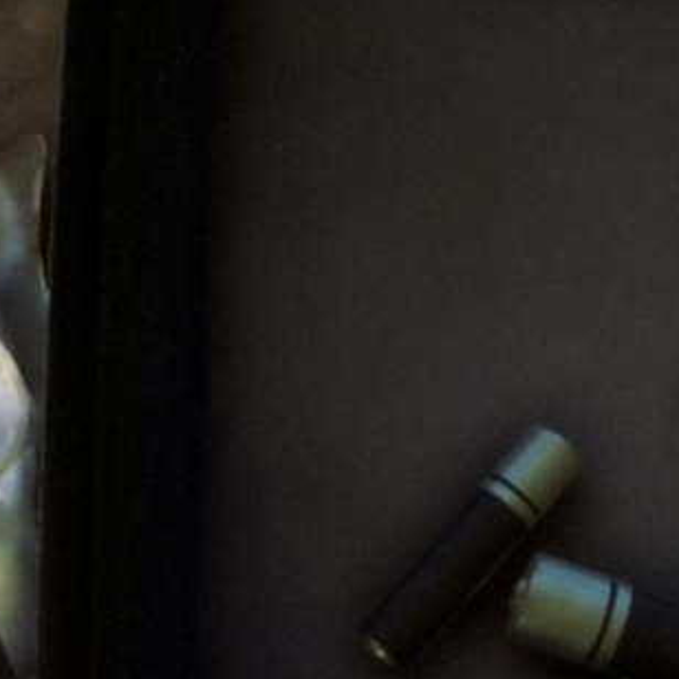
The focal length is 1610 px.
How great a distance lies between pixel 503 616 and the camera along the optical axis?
0.254 metres

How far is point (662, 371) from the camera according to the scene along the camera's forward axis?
0.263m

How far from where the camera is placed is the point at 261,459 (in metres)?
0.258

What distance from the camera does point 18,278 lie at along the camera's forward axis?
0.258 meters

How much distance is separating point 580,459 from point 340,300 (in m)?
0.047

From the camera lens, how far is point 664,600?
245mm

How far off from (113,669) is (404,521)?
0.060 meters

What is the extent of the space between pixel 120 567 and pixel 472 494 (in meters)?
0.060

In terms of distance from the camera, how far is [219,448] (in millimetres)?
258

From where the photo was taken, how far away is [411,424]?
0.260 meters

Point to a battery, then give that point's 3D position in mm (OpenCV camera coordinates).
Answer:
[607, 636], at (40, 44, 240)

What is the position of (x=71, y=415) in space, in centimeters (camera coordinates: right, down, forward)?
(-3.6, 1.0, 21.4)

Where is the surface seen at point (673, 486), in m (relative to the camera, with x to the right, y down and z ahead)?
(0.053, 0.024, 0.259)

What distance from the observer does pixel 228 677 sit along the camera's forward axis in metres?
0.250
